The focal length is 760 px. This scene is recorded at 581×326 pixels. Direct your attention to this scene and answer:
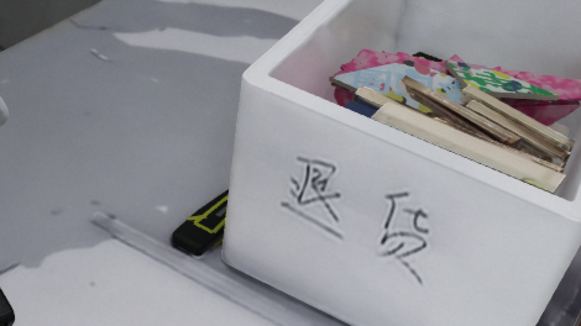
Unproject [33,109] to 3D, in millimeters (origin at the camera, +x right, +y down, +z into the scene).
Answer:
(-285, -60, 849)

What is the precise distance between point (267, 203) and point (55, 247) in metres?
0.210

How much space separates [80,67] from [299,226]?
1.394ft

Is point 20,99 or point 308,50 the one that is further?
point 20,99

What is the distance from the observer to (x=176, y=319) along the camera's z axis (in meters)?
0.654

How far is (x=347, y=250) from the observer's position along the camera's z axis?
621mm

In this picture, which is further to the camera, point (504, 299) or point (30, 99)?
point (30, 99)

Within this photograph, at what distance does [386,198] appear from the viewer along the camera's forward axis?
572 mm

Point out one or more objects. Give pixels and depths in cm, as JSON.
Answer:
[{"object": "booklet", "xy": [534, 140], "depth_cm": 61.3}, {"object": "thin picture book", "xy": [509, 87], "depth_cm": 70.5}]

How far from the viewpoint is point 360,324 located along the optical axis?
66.2 cm

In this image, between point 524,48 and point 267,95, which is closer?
point 267,95

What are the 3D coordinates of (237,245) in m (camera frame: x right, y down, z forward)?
(-0.047, 0.074, 0.684)

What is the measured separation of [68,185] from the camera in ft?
2.502

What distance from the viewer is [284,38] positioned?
2.073ft

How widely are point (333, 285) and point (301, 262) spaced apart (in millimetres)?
34

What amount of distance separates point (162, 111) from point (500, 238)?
18.17 inches

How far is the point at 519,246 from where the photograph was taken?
0.536 m

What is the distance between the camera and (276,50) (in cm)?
61.7
